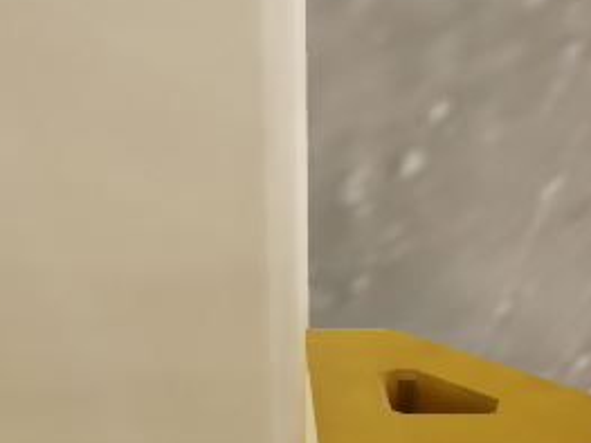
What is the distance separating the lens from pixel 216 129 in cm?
7.0

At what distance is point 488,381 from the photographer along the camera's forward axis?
0.324 ft

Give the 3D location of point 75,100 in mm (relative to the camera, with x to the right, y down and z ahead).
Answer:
(-7, -4, 69)

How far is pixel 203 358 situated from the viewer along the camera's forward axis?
0.257ft

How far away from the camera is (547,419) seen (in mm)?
94

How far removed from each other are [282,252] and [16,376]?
12 millimetres

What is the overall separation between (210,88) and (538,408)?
1.28 inches

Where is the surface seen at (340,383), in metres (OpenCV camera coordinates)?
(0.002, 0.008, 0.099)

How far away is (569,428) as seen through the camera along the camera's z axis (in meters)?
0.09

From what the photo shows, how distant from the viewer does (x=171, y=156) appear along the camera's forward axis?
0.07 meters

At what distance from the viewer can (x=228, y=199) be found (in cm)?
7.3

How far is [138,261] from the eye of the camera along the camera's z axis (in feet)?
0.25

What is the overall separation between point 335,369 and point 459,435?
10mm

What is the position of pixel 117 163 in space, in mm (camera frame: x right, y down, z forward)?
(-6, -2, 71)

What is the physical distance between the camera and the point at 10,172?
7.2 cm
